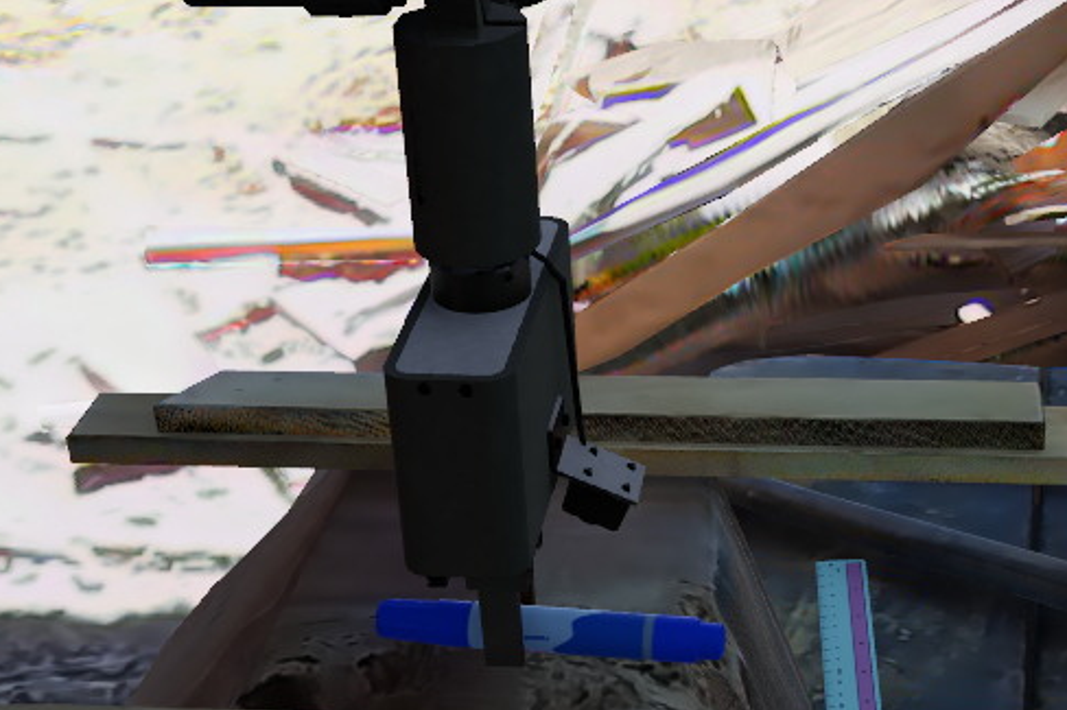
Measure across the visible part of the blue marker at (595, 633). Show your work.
True span ≈ 8.2 cm
Endpoints: (522, 628), (725, 642)
Span in pixels = √((725 - 522)² + (642 - 628)²) = 203 px
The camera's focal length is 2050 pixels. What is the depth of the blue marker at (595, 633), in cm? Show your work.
Distance = focal length · true span / span in pixels = 2050 · 8.2 / 203 = 82.8 cm
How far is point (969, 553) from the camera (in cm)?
115.2
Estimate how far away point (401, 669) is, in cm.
86.3
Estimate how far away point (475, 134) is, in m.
0.71
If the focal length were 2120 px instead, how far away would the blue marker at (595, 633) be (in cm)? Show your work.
Distance = focal length · true span / span in pixels = 2120 · 8.2 / 203 = 85.6 cm
